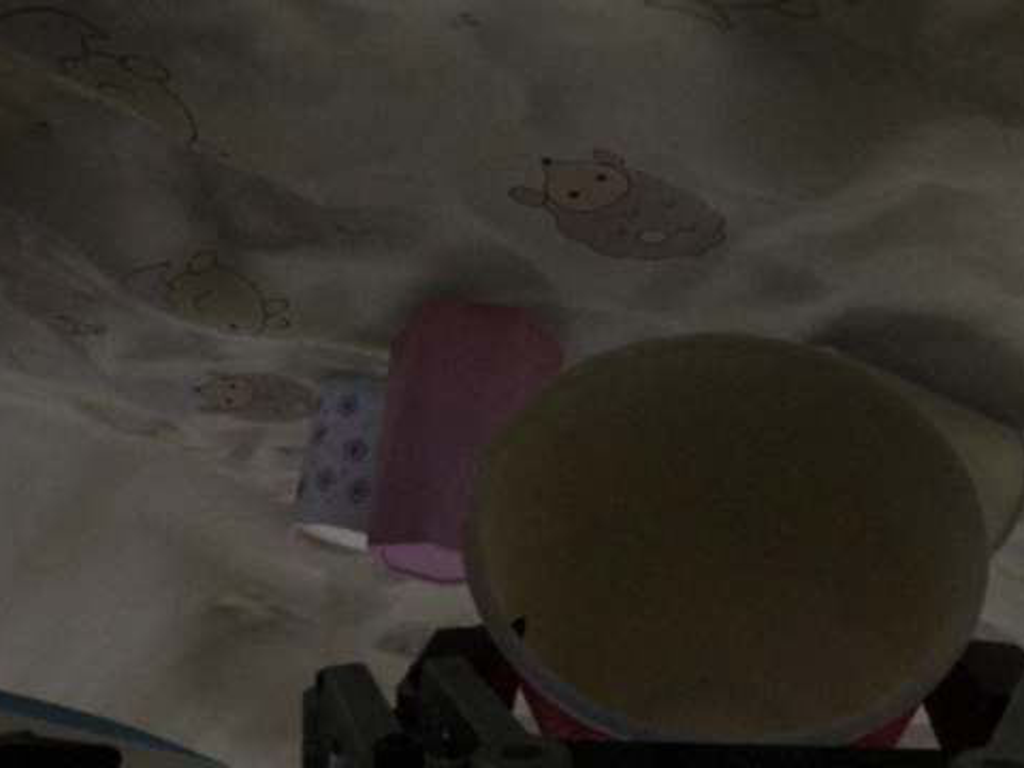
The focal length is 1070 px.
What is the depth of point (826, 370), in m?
0.209
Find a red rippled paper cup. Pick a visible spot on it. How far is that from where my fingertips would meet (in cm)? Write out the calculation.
Where the fingertips would meet: at (713, 623), depth ≈ 22.8 cm
Red rippled paper cup: at (696, 468), depth ≈ 23.8 cm
Ahead = object depth - fingertip depth = 23.8 - 22.8 = 1.0 cm
Right of the fingertips ≈ -0.3 cm
Down from the fingertips ≈ -3.2 cm
Total distance = √(ahead² + right² + down²) = √(1.0² + (-0.3)² + (-3.2)²) = 3.4 cm
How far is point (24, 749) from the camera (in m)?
0.351
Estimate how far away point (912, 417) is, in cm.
19.8
